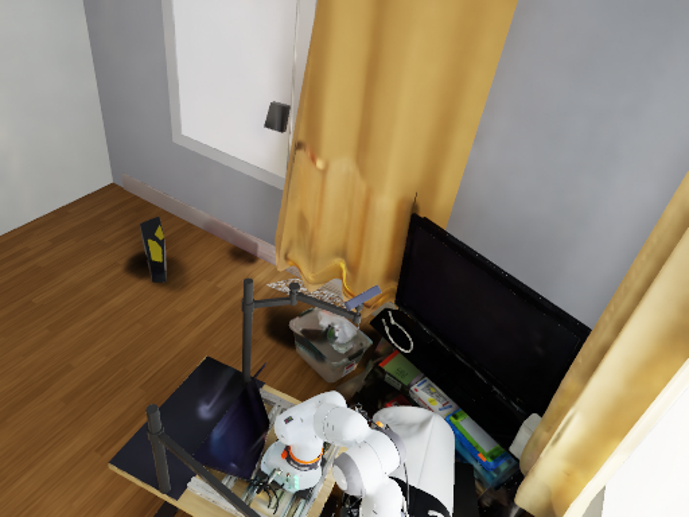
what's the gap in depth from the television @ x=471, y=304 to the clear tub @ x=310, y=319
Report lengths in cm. 90 cm
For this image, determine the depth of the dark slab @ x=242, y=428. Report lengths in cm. 198 cm
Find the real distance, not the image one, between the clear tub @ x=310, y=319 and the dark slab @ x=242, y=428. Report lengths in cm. 141 cm
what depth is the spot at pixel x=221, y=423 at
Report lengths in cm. 199 cm
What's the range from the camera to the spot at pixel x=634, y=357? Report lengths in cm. 141 cm
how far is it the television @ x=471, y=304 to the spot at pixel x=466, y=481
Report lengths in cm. 79 cm
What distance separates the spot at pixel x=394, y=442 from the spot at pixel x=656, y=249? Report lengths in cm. 87 cm
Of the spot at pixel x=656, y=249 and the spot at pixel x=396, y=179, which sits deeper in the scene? the spot at pixel x=396, y=179
